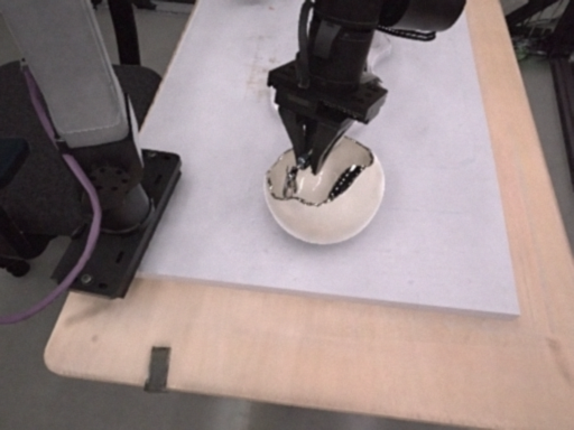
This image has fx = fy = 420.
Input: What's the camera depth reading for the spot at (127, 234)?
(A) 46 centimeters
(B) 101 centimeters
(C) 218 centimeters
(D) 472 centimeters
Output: A
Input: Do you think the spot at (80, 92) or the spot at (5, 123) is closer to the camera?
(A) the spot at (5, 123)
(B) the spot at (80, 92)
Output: B
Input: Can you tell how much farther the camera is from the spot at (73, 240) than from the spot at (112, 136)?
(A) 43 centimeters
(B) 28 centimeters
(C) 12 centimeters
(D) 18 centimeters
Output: C
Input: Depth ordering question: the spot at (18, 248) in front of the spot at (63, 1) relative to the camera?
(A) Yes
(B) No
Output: B
